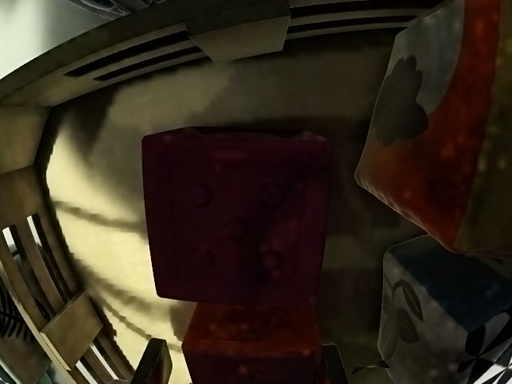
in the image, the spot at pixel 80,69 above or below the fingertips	above
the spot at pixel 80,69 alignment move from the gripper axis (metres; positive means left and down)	(0.06, -0.12)
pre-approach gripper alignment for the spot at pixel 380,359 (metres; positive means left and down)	(-0.09, 0.06)
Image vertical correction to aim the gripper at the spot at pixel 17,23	up
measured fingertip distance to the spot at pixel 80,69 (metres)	0.14
